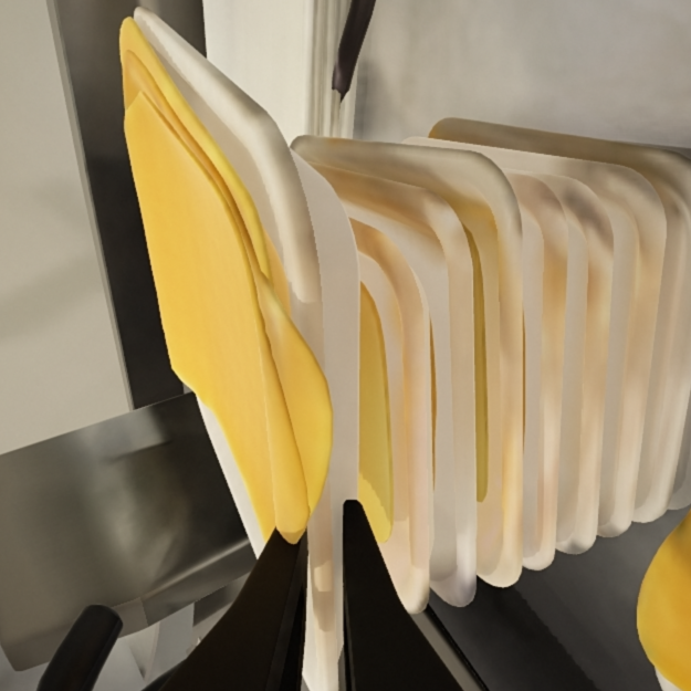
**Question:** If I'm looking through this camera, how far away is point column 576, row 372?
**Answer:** 21.1 centimetres.

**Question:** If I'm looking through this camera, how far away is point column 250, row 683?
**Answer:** 8.1 centimetres.

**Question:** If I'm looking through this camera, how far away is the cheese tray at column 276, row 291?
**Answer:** 10.1 centimetres.

